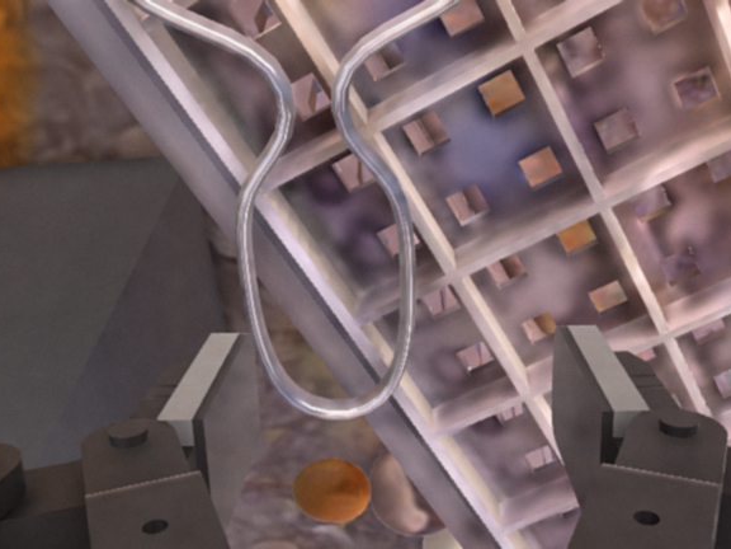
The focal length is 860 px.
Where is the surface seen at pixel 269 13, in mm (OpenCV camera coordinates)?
(-34, -93, 308)

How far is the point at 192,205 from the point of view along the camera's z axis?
0.504 metres

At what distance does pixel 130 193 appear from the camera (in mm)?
464

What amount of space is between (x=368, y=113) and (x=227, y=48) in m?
0.037

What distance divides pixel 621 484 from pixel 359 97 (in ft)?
0.419

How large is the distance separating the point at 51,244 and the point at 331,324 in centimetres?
23.7

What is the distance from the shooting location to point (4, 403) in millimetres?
312

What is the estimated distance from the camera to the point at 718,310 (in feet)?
0.695

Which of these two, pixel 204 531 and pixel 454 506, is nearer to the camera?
pixel 204 531

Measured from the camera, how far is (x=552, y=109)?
187 millimetres

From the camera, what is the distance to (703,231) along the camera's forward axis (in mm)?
212

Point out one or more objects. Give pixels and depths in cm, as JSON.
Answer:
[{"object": "metal utensil", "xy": [249, 289], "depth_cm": 20.3}]

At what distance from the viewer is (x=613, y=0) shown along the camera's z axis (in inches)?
6.84

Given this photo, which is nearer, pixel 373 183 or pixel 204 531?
pixel 204 531

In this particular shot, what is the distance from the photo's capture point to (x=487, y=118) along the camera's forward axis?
19.8 cm

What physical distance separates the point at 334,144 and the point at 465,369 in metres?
0.078

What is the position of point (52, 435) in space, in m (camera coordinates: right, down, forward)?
(-0.106, 0.054, 0.295)

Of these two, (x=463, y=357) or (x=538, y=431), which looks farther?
(x=463, y=357)
